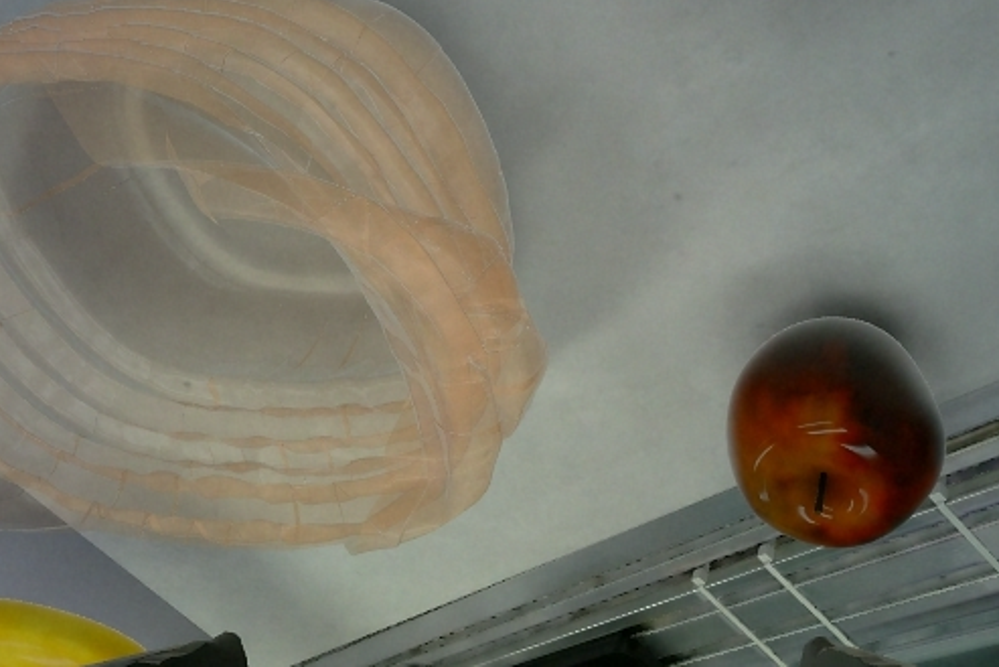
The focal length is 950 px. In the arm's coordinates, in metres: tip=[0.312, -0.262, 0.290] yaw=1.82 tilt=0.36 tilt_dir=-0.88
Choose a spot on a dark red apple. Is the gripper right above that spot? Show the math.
Dark red apple: pixel (854, 434)
Spot straight below the gripper: (789, 29)
Gap right in the picture: about 0.047 m
Gap up in the picture: about -0.103 m
Picture right, in the arm's axes = (cos(yaw), sin(yaw)) = (cos(1.82), sin(1.82)) = (-0.247, 0.969)
Picture up, in the arm's axes = (-sin(yaw), cos(yaw)) = (-0.969, -0.247)
Move = gap right * picture right + gap up * picture up = 0.047 * (-0.247, 0.969) + (-0.103) * (-0.969, -0.247) = (0.088, 0.071) m
Target = tip + move = (0.312, -0.262) + (0.088, 0.071) = (0.400, -0.191) m
Length of the move = sqrt(0.088^2 + 0.071^2) = 0.113 m
Lined up (within 0.02 m)? 0.113 >= 0.02, so no
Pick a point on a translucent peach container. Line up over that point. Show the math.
Translucent peach container: pixel (217, 213)
Spot straight below the gripper: (789, 29)
Gap right in the picture: about -0.121 m
Gap up in the picture: about -0.010 m
Picture right, in the arm's axes = (cos(yaw), sin(yaw)) = (cos(1.82), sin(1.82)) = (-0.247, 0.969)
Picture up, in the arm's axes = (-sin(yaw), cos(yaw)) = (-0.969, -0.247)
Move = gap right * picture right + gap up * picture up = -0.121 * (-0.247, 0.969) + (-0.010) * (-0.969, -0.247) = (0.040, -0.115) m
Target = tip + move = (0.312, -0.262) + (0.040, -0.115) = (0.352, -0.377) m
Length of the move = sqrt(0.040^2 + (-0.115)^2) = 0.122 m
Lined up to begin with (within 0.02 m)? 0.122 >= 0.02, so no
